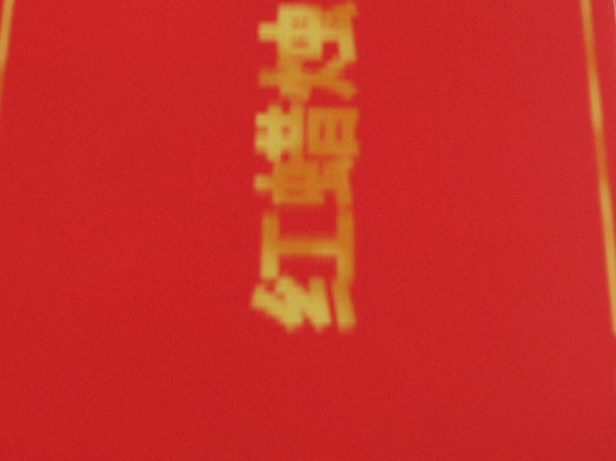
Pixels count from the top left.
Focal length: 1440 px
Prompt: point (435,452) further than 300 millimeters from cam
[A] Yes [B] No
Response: B

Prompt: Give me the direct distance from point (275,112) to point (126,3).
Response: 19 millimeters

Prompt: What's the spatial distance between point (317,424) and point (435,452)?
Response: 10 millimeters

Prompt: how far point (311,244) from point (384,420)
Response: 17 millimeters

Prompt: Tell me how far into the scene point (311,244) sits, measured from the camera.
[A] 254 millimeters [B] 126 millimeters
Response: B

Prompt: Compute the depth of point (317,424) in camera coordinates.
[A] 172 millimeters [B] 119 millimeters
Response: B

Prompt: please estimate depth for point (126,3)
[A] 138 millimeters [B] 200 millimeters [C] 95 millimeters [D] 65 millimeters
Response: A

